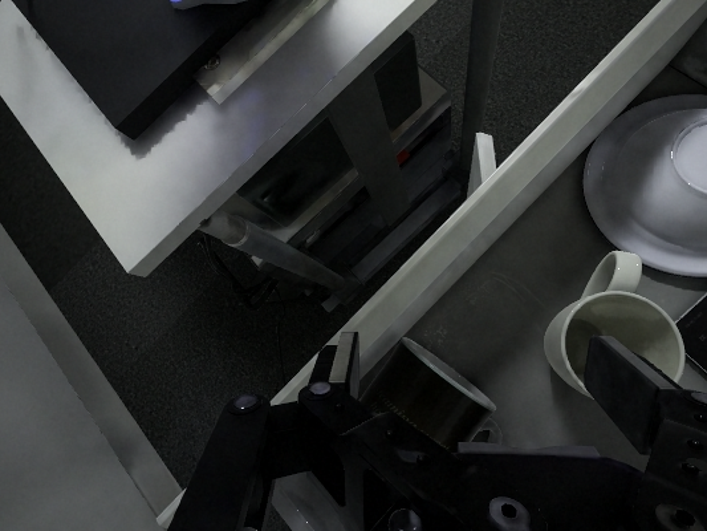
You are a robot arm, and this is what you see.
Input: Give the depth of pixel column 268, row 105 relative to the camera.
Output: 39.2 cm.
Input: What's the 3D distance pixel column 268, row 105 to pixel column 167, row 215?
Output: 14.5 cm.
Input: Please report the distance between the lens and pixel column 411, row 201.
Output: 100.9 cm.
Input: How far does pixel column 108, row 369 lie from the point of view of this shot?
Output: 124.3 cm.
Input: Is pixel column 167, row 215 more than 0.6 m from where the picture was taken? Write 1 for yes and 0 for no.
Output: 0
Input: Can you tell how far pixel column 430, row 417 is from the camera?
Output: 27.3 cm.
